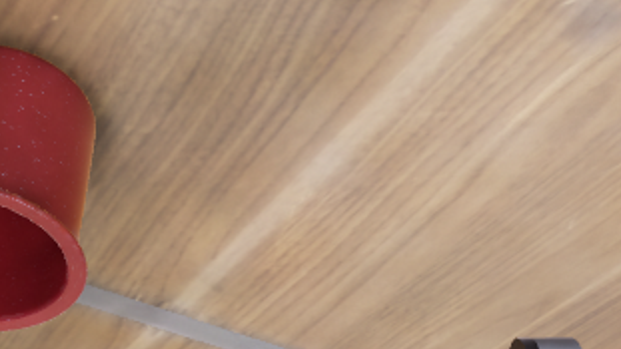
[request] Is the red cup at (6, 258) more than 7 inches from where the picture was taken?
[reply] yes
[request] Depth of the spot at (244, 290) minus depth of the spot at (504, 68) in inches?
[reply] 4.4 inches
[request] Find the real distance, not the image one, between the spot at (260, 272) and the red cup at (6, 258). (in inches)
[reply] 5.5 inches
